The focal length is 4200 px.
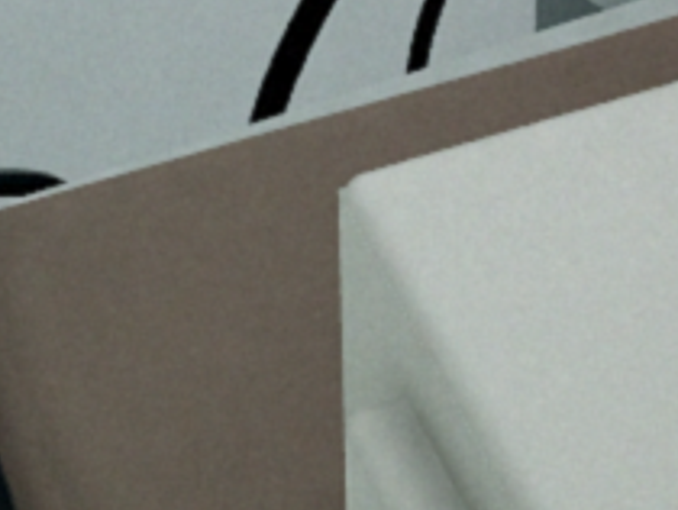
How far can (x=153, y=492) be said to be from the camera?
38.50 inches

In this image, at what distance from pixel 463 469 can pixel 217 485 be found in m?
0.241

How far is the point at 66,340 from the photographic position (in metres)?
1.011

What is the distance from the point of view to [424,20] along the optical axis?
4.012ft

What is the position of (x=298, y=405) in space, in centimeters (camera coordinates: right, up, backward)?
(-1.0, -3.6, -99.6)

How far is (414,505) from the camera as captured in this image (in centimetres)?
75.0

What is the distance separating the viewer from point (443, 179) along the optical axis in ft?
2.516

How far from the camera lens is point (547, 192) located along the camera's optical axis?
2.507 feet

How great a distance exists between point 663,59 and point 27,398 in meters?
0.194

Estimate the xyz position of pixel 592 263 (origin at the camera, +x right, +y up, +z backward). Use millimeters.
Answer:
(45, -1, -752)

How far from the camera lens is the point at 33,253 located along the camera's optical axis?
3.385 feet

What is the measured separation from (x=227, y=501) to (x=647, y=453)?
0.268 metres

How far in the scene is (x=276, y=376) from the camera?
3.288 feet

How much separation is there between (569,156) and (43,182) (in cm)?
32.6

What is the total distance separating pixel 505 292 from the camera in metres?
0.747

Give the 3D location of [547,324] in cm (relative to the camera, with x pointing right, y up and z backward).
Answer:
(3.7, -1.2, -74.2)
